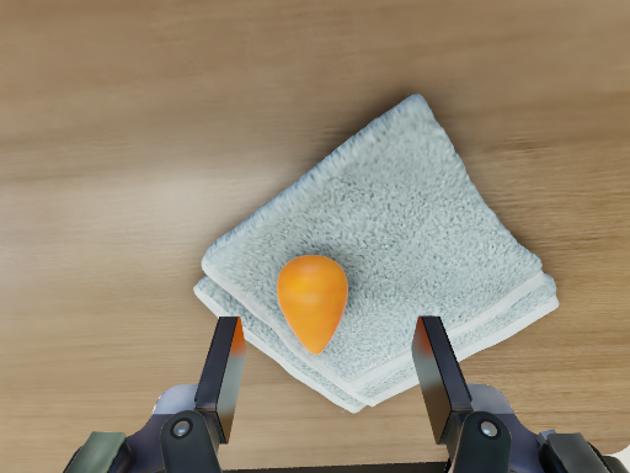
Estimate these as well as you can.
Q: camera to pixel [548, 5] distance pls
Give it in inches. Format: JSON
A: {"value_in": 7}
Q: What's the distance from my viewpoint to the orange toy carrot at [313, 308], in inches? Format: JSON
A: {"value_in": 8}
Q: Can you see whether pixel [74, 292] or pixel [7, 48] is farther from the camera? Format: JSON
A: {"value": "pixel [74, 292]"}
Q: Tell me how far into the scene pixel [310, 136] sits, measured from the camera. Give it in inches. Format: JSON
A: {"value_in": 8}
Q: Let me know the depth of pixel [606, 346]. Give it in inches. Format: JSON
A: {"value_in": 11}
